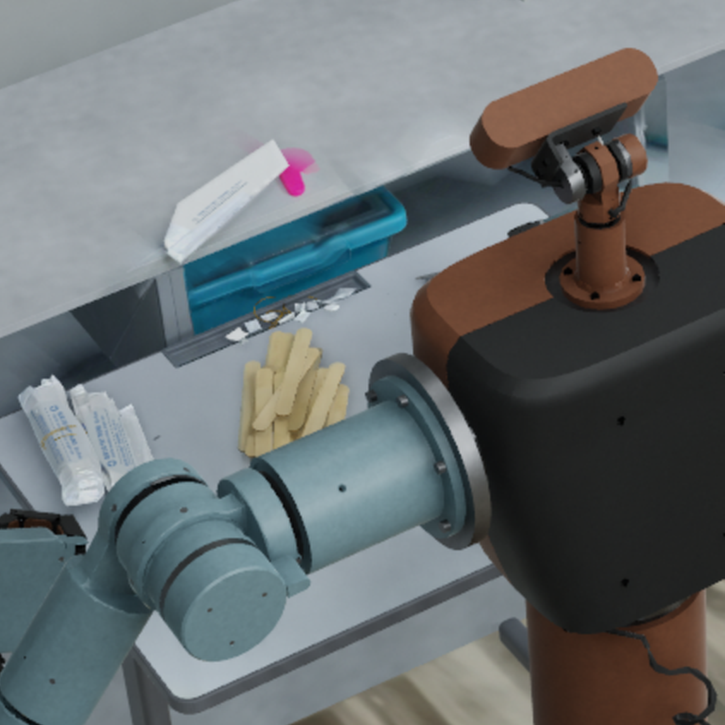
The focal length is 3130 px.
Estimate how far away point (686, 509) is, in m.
2.567
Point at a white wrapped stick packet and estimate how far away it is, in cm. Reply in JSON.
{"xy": [83, 468], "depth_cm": 321.1}
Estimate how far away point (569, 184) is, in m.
2.428
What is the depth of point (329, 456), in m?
2.466
